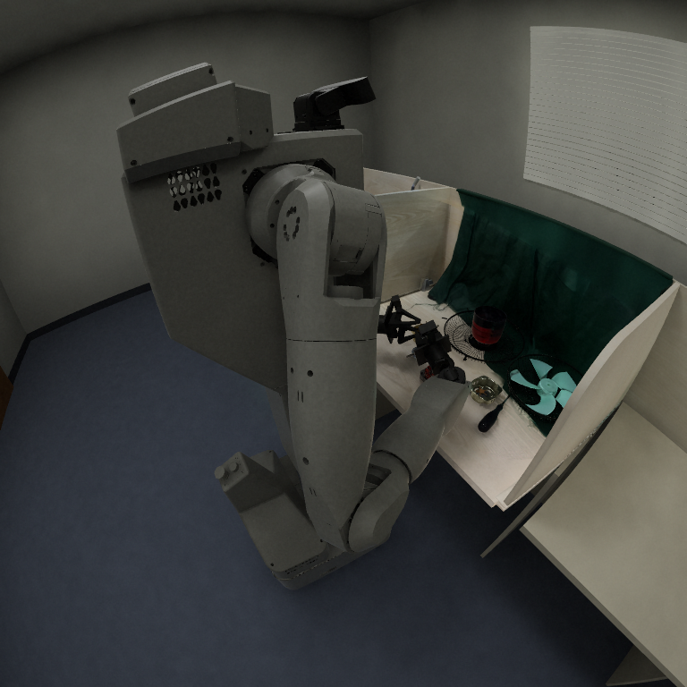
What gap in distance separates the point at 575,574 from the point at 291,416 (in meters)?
0.700

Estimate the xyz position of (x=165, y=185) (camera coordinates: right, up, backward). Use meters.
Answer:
(-0.242, 0.215, -0.375)

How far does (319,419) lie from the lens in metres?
0.377

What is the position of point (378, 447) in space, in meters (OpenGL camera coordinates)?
(0.062, -0.182, -0.562)

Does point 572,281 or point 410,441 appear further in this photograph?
point 572,281

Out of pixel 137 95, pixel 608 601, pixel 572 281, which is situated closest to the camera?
pixel 137 95

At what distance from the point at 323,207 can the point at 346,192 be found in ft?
0.144

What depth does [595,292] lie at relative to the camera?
80.0 cm

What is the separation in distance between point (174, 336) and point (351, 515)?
1.291 feet

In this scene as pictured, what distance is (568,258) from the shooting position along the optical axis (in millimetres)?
850

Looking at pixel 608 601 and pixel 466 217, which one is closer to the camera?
pixel 608 601

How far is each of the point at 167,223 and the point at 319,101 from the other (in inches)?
12.67

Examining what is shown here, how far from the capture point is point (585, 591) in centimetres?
44.4

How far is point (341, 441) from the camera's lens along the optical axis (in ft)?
1.249

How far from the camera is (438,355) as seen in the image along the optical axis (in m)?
0.824

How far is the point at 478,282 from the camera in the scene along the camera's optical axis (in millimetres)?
1271

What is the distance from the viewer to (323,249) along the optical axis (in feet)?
1.139
